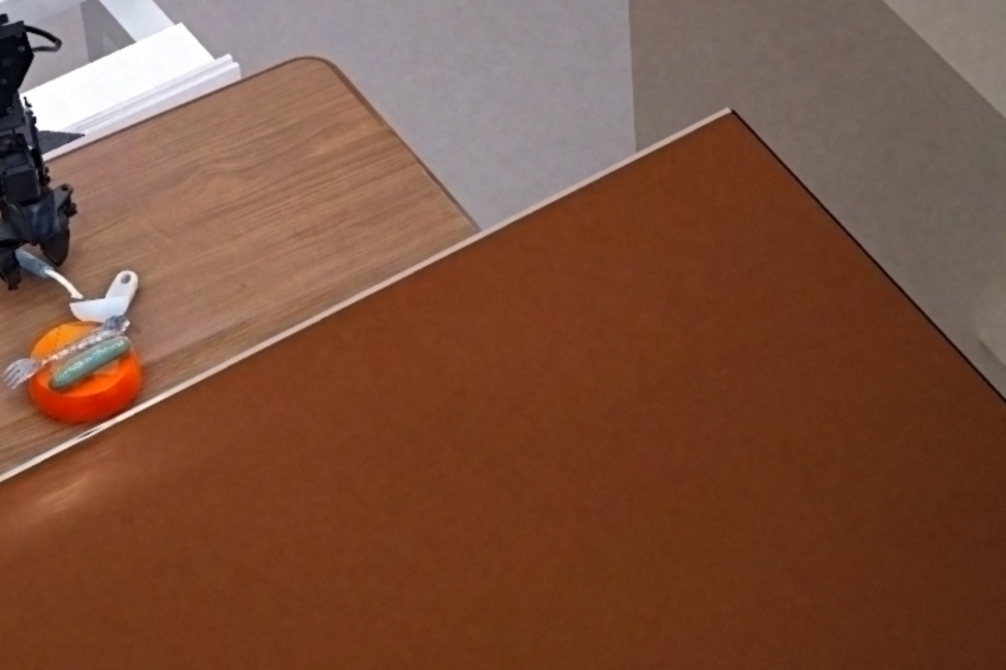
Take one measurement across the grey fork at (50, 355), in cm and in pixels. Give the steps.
Actual size ≈ 11.3 cm
Opposite edges: (4, 380), (126, 317)
Apparent size = √((126 - 4)² + (380 - 317)²) = 137 px
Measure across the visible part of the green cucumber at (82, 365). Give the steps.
Actual size ≈ 7.7 cm
Opposite edges: (48, 386), (128, 339)
Apparent size = √((128 - 48)² + (386 - 339)²) = 93 px
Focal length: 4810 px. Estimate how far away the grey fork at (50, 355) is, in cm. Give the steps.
Depth = focal length · actual size / apparent size = 4810 · 11.3 / 137 = 396.7 cm
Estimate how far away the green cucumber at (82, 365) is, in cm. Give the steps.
Depth = focal length · actual size / apparent size = 4810 · 7.7 / 93 = 398.2 cm
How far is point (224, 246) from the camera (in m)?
4.006
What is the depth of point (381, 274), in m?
3.966
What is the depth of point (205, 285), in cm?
397.4
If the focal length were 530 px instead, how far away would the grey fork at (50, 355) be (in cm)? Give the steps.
Depth = focal length · actual size / apparent size = 530 · 11.3 / 137 = 43.7 cm
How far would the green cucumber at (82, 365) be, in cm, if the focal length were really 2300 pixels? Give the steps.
Depth = focal length · actual size / apparent size = 2300 · 7.7 / 93 = 190.4 cm
